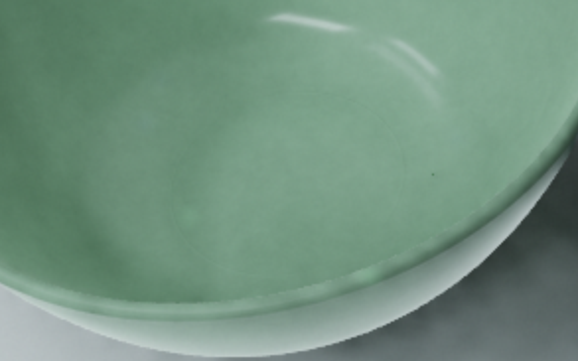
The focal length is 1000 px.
Order the green bowl seen at (166, 56) and the surface at (492, 233) by distance to the camera: which is closest? Tell me briefly. Answer: The surface at (492, 233) is in front.
Which of the surface at (172, 344) and the surface at (18, 79) is at the front, depth-wise? Tell me briefly. Answer: the surface at (172, 344)
Determine the distance from the green bowl seen at (166, 56) to the surface at (172, 344). I need it in centimeters. Tell me briefly. Answer: They're about 9.8 centimeters apart.
Find the depth of the surface at (172, 182). I need it in centimeters. Tell me briefly. Answer: About 21.6 centimeters.
So how far is the surface at (492, 233) from the surface at (360, 117)? I need it in centimeters. Tell me briefly. Answer: About 7.9 centimeters.
How far from the camera would you say the surface at (448, 204) is? I need it in centimeters. Tell me briefly. Answer: I'd say 19.6 centimeters.
The surface at (413, 174) is less than 10 centimeters from camera, true? (yes/no) Answer: no
Checking: how far is the surface at (18, 79) from the surface at (172, 182)? I need it in centimeters. Tell me briefly. Answer: 3.8 centimeters
